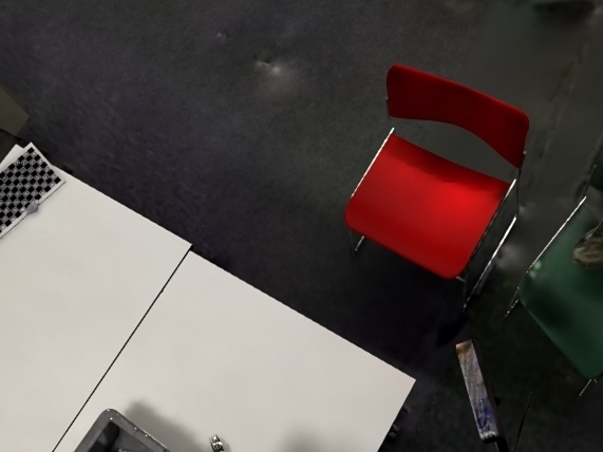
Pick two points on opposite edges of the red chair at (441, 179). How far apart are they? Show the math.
Actual span ≈ 57.8 cm
Endpoints: (415, 262), (470, 88)
Span in pixels = sqrt((470 - 415)^2 + (262 - 88)^2) = 182 px
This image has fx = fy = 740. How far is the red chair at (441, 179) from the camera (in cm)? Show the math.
Distance from the camera = focal length * actual span / span in pixels = 740 * 57.8 / 182 = 235.0 cm
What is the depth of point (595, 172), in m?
2.20
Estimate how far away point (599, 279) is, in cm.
221.6
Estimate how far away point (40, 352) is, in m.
2.13
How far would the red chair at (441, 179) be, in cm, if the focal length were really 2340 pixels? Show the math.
Distance from the camera = focal length * actual span / span in pixels = 2340 * 57.8 / 182 = 743.1 cm
